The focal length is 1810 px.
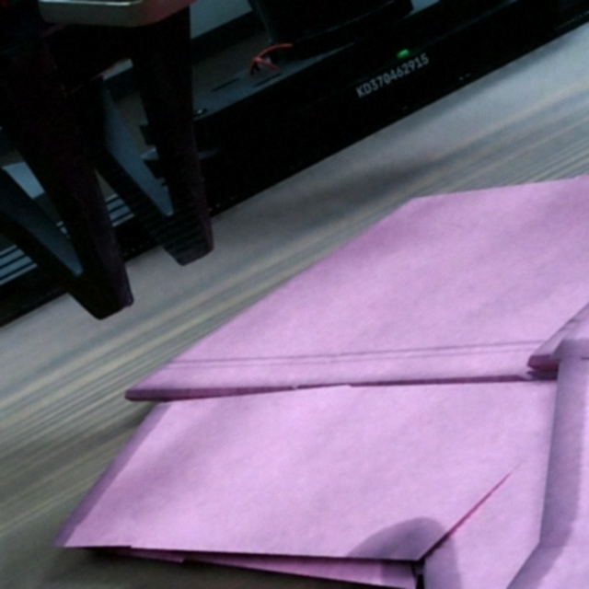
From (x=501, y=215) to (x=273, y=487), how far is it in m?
0.175

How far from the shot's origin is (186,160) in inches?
20.42

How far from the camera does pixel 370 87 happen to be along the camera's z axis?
79.9 cm

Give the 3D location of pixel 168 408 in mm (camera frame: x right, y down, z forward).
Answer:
(-36, 33, 525)

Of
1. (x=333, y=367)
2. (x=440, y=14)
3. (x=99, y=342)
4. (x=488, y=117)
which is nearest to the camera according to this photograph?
(x=333, y=367)

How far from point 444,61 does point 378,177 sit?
11.9 centimetres

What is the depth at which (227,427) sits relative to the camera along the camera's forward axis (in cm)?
48.5

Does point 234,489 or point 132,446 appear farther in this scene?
point 132,446

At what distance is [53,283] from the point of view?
29.29 inches

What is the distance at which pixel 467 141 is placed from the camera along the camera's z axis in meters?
0.727

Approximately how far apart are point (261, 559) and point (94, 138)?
0.177m

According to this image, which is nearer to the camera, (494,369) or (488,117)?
(494,369)

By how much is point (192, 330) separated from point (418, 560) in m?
0.255

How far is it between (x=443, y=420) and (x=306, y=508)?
0.043 metres

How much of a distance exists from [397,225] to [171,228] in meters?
0.104

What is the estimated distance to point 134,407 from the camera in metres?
0.565

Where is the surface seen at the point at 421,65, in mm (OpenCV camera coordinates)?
(57, -102, 811)

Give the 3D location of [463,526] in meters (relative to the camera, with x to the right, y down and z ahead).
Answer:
(0.036, 0.049, 0.381)

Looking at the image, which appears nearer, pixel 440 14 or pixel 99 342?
pixel 99 342

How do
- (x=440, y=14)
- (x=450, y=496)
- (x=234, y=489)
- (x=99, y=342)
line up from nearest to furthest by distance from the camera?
1. (x=450, y=496)
2. (x=234, y=489)
3. (x=99, y=342)
4. (x=440, y=14)

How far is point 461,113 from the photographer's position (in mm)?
779

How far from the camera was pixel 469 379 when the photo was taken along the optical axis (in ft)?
1.477

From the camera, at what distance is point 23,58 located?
1.553ft
